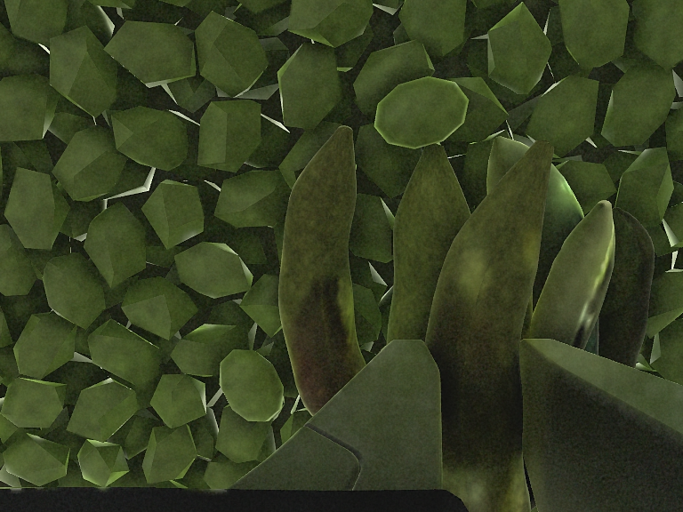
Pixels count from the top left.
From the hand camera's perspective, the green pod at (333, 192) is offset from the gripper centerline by 2.2 centimeters up.
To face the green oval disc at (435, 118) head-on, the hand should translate 0.3 centimeters to the left and 3.2 centimeters up.
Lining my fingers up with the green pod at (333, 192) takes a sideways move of 1.7 centimeters to the left.
